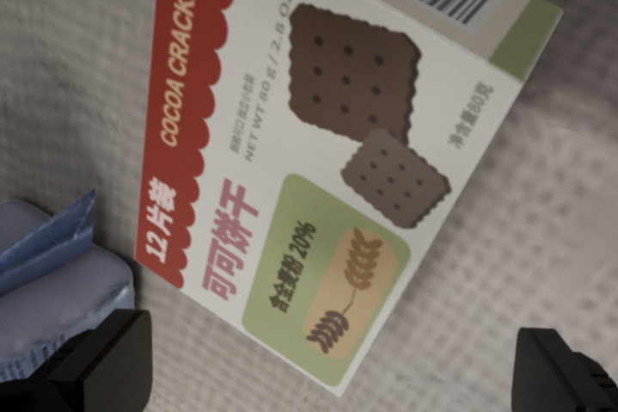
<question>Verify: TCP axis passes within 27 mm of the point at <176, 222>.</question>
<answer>No.</answer>
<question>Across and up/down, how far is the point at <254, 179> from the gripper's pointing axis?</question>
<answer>25 mm left; 30 mm up.</answer>
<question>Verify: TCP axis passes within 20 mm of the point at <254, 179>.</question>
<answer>No.</answer>
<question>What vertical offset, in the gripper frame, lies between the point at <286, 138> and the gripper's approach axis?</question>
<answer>44 mm up.</answer>
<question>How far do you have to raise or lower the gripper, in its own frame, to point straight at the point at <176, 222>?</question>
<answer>10 mm up.</answer>
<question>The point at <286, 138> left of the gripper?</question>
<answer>Yes.</answer>
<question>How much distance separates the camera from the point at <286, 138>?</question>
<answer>185 mm.</answer>
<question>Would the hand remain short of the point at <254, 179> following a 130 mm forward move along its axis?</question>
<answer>No.</answer>
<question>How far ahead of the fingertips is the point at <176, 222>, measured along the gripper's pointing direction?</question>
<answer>83 mm.</answer>
